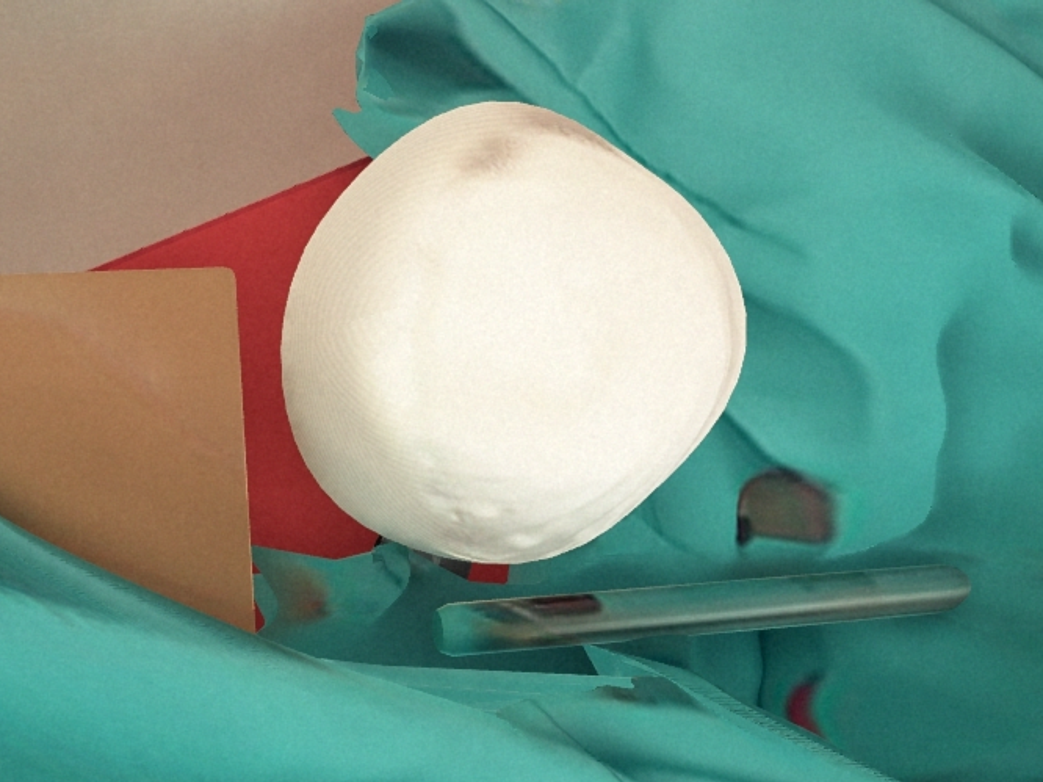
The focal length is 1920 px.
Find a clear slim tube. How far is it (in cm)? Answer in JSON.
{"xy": [597, 615], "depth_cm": 37.3}
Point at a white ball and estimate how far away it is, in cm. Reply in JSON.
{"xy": [448, 276], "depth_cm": 30.6}
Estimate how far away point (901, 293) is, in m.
0.381
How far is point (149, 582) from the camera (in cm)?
33.7
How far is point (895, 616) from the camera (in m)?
0.389
